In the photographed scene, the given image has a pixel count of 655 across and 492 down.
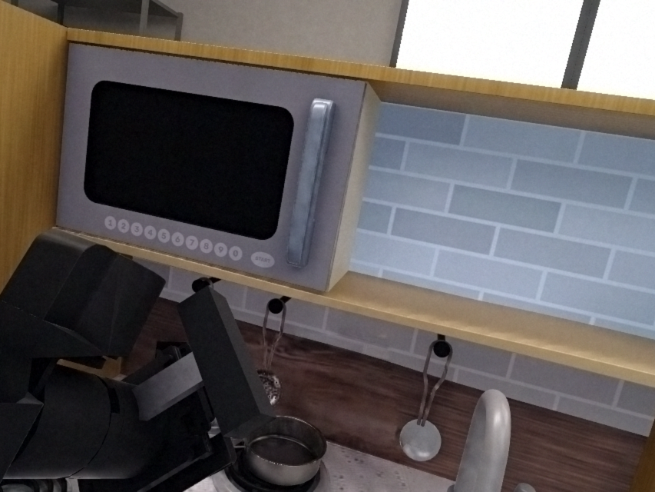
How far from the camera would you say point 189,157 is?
1.522 feet

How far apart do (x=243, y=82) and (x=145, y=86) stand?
0.341 feet

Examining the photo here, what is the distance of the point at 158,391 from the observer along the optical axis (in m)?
0.28

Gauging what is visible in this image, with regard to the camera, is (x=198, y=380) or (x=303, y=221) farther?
(x=303, y=221)

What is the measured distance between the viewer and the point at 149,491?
11.98 inches

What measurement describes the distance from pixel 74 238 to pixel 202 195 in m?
0.24

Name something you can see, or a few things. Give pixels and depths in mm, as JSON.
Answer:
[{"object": "tap spout", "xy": [492, 425], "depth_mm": 378}, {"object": "hanging ladle", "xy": [418, 438], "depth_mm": 555}, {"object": "hanging skimmer", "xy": [274, 390], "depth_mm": 579}, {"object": "silver metal pot", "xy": [273, 456], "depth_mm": 544}, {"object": "microwave", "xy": [203, 157], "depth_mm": 460}]

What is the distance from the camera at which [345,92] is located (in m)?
0.41

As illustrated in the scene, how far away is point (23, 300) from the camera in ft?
0.71

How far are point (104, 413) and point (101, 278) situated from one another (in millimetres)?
76

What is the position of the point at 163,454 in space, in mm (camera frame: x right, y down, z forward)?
(-104, 133, 294)

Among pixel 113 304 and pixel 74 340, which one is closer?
pixel 74 340

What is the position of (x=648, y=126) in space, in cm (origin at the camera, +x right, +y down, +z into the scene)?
(27.1, -10.1, 41.3)

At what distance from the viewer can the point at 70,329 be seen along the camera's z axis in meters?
0.23

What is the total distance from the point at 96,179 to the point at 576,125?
49.2 centimetres

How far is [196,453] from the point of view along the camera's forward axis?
11.60 inches

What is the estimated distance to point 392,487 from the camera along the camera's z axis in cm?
56.6

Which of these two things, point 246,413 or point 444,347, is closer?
point 246,413
